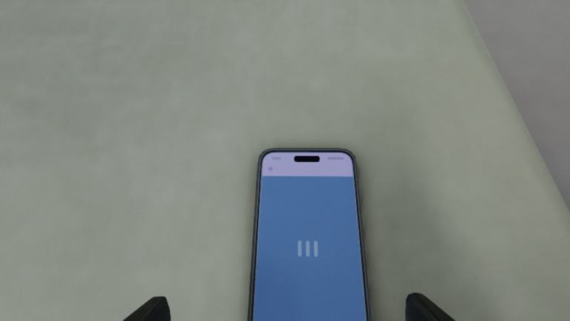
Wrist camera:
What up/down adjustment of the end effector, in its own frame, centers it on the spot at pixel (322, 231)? down by 0.7 inches
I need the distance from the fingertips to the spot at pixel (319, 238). 2.8 inches
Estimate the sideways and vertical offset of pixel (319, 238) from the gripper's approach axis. right by 0.9 inches; down by 0.8 inches
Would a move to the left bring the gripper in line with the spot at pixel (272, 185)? yes
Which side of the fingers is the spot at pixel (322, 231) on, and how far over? right by 1.0 inches
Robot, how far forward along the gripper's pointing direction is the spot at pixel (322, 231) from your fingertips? 2.7 inches
